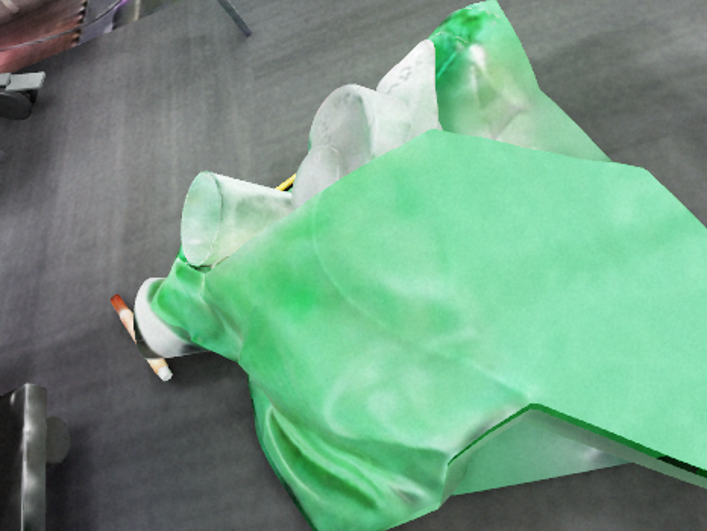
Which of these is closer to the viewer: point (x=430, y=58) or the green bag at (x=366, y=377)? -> The green bag at (x=366, y=377)
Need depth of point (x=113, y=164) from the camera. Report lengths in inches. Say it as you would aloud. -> Twenty-five inches
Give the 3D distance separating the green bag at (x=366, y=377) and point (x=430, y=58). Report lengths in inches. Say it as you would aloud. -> Twelve inches
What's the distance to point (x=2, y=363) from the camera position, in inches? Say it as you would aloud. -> Twenty-two inches
